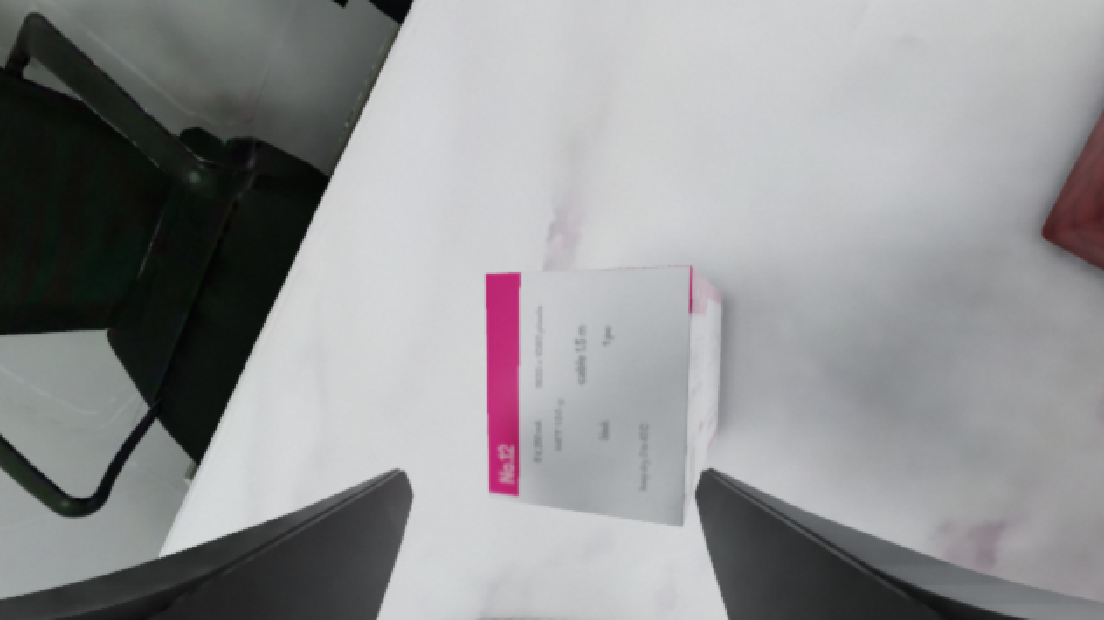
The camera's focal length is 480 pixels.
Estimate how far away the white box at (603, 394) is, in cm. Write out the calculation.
True span ≈ 7.6 cm
Opposite edges: (603, 268), (603, 515)
Span in pixels = 515 − 268 = 247 px
Depth = focal length × true span ÷ span in pixels = 480 × 7.6 ÷ 247 = 14.8 cm
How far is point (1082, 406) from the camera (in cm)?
20.3
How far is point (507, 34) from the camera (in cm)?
27.4
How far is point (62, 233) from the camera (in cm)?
68.3
